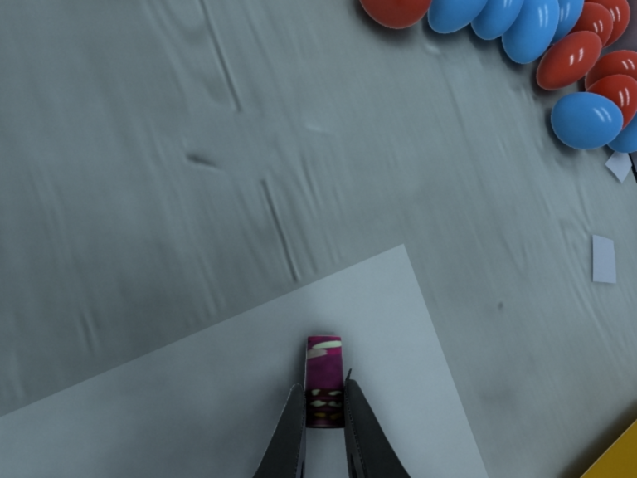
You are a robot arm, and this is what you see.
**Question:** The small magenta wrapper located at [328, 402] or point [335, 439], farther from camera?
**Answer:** I'd go with point [335, 439].

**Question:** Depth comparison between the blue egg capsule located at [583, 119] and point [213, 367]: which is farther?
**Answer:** The blue egg capsule located at [583, 119] is further away.

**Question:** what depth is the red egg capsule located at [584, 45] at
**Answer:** About 15.4 cm.

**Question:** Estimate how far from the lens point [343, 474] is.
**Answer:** Roughly 10.5 cm.

